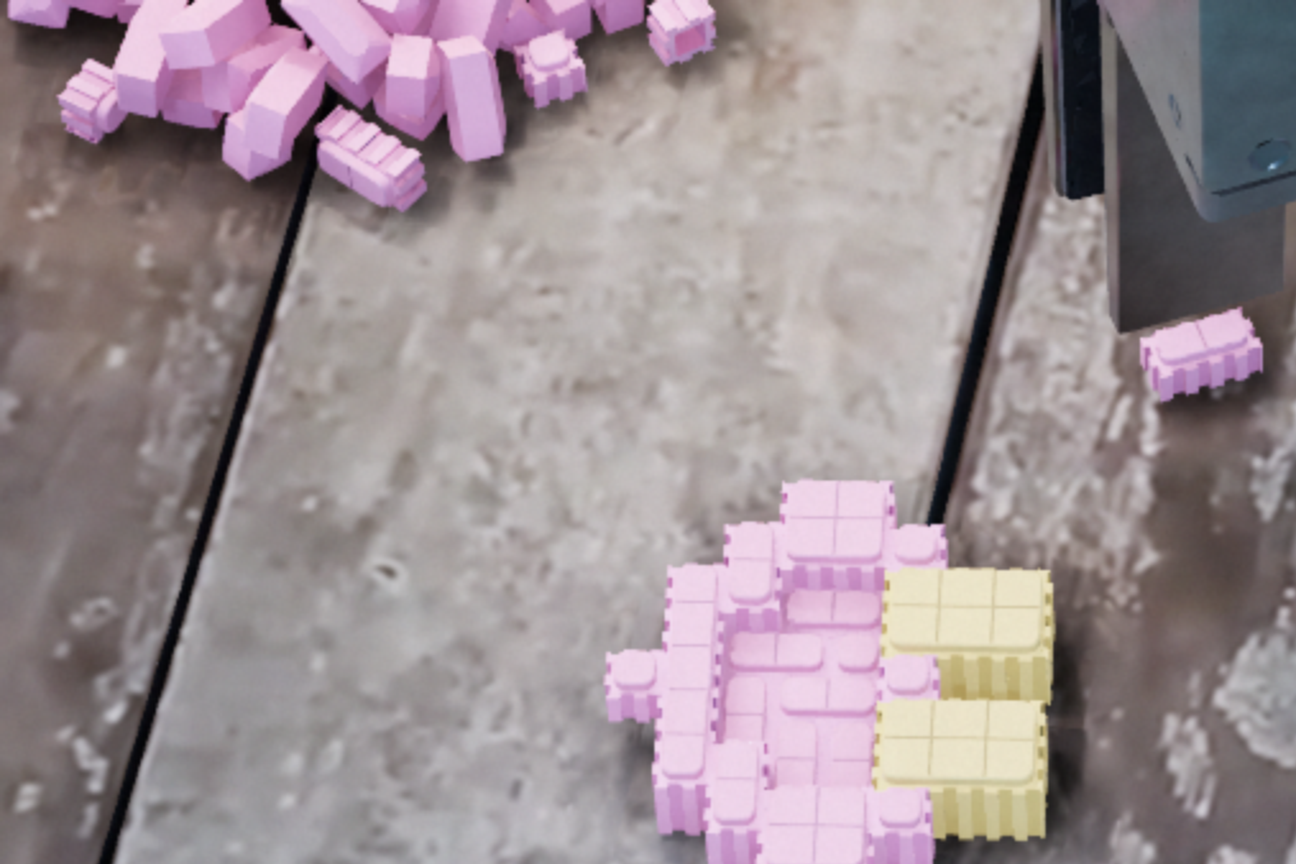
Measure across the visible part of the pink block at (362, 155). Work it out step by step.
Actual size ≈ 1.7 cm
Edges: (317, 127), (422, 193)
Apparent size = sqrt((422 - 317)^2 + (193 - 127)^2) = 124 px
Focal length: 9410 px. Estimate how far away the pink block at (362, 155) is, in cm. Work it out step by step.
Distance from the camera = focal length * actual size / apparent size = 9410 * 1.7 / 124 = 129.0 cm
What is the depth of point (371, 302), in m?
1.292
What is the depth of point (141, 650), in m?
1.257
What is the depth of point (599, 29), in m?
1.320
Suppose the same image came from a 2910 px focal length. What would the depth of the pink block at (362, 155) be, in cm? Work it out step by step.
Distance from the camera = focal length * actual size / apparent size = 2910 * 1.7 / 124 = 39.9 cm
